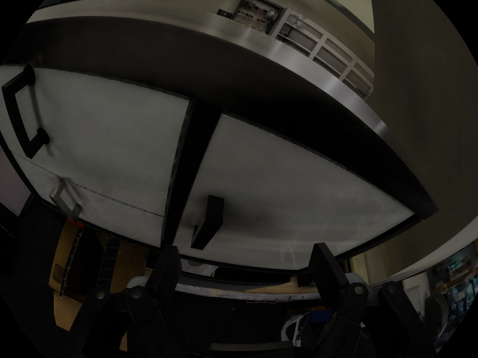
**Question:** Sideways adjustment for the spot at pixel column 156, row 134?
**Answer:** 6.3 cm to the left to line up with the spot at pixel column 156, row 134.

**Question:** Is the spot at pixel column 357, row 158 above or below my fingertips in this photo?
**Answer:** The spot at pixel column 357, row 158 appears above the fingertips in the photo.

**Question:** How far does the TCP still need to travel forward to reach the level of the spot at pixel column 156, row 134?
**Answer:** 2.3 cm from the fingertips.

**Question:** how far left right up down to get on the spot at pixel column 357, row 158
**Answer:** Correction is 8.3 cm to the right and 6.0 cm up.

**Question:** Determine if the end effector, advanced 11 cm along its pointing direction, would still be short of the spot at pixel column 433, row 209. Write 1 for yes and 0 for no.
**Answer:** 0

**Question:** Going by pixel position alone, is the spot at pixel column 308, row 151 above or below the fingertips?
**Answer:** In the picture, the spot at pixel column 308, row 151 is above the fingertips.

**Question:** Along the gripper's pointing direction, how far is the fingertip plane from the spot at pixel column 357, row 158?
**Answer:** The spot at pixel column 357, row 158: 1.4 cm.

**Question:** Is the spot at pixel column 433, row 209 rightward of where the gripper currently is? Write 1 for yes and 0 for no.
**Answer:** 1

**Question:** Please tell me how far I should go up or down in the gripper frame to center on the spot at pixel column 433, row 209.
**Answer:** The gripper's vertical error to the spot at pixel column 433, row 209, expressed in its own frame, is 1.9 cm down.

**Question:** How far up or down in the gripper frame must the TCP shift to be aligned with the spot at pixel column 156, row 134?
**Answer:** Around 7.4 cm up, I think.

